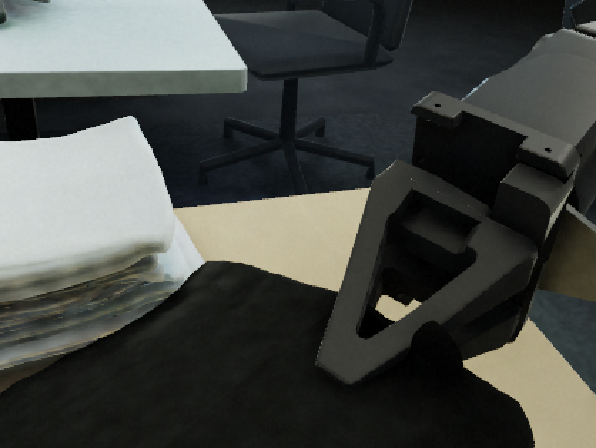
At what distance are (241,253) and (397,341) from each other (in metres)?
0.332

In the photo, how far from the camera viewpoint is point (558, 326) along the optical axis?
60.83 inches

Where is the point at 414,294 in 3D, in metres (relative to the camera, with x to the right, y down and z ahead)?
(0.049, 0.027, 0.242)

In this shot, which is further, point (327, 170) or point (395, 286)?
point (327, 170)

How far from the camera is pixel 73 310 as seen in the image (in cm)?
40.0

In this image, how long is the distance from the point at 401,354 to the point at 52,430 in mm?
106

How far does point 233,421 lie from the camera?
0.607 ft

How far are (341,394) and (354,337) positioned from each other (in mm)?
18

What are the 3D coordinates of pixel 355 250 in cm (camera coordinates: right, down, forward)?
(2.3, 0.9, 21.8)

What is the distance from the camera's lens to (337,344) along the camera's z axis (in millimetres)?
199

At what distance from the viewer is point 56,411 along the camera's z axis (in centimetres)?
20.4

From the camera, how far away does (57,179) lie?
43.0cm

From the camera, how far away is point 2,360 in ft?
1.268

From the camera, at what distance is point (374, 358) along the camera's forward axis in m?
0.194

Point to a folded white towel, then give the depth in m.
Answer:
(100, 201), 0.407 m

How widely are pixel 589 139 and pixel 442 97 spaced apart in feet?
0.210
